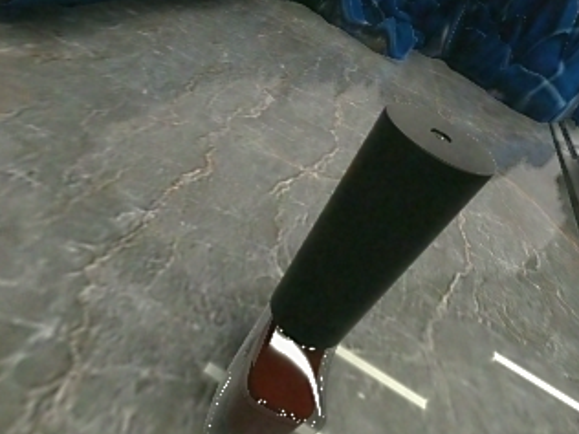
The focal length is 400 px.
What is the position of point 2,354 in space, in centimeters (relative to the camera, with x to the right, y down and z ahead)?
(-5.5, 2.6, 6.6)

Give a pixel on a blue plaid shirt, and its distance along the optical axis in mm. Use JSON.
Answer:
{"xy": [528, 35], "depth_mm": 452}

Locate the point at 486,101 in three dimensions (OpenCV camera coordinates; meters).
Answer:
(0.173, -0.095, 0.424)

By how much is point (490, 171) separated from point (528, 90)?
1.429 ft

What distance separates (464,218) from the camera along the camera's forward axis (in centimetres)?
20.4

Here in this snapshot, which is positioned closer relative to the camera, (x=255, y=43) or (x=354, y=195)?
(x=354, y=195)

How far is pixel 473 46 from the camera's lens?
0.46m

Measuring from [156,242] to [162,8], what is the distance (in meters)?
0.20

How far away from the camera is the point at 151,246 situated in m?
0.10

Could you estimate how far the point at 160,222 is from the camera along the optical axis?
11.4 centimetres

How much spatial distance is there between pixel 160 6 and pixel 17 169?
0.18 meters

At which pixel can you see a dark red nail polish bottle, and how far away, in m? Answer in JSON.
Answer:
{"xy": [294, 385], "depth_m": 0.060}

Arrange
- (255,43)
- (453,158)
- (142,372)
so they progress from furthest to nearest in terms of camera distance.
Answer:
(255,43) > (142,372) > (453,158)

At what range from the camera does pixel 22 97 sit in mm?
132

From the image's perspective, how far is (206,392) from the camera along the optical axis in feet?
0.26

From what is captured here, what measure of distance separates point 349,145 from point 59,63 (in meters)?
0.13

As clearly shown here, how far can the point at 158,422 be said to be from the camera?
0.227ft

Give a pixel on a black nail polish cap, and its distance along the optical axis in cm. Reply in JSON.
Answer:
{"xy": [380, 215], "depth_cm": 5.2}

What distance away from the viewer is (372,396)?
0.10m
